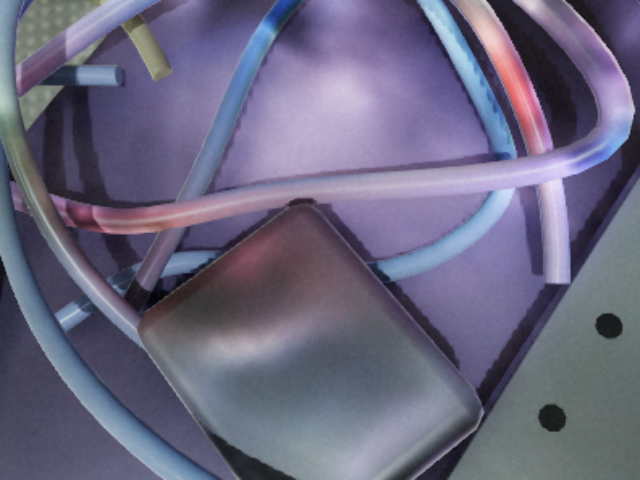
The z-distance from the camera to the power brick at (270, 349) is 13.6 cm.
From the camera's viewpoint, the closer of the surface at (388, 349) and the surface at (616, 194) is the surface at (388, 349).
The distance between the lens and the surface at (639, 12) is 19.0 cm.
